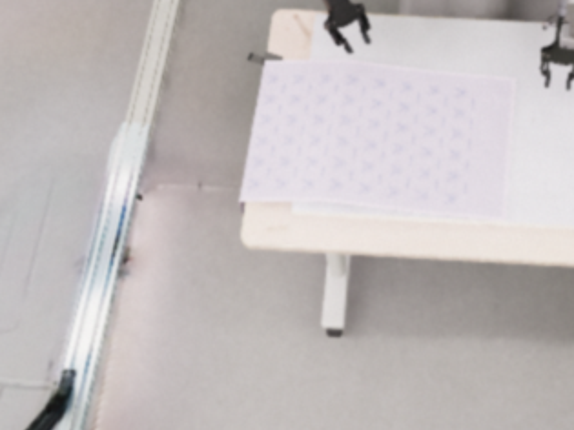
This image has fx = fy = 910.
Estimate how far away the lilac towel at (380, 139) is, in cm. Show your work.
Actual size: about 56.0 cm
Endpoints: (250, 139), (512, 140)
Size in pixels = sqrt((512 - 250)^2 + (140 - 139)^2) = 262 px
Depth = focal length * actual size / size in pixels = 910 * 56.0 / 262 = 194.5 cm
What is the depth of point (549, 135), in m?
1.949
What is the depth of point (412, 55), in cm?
202.4
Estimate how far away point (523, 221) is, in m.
1.873
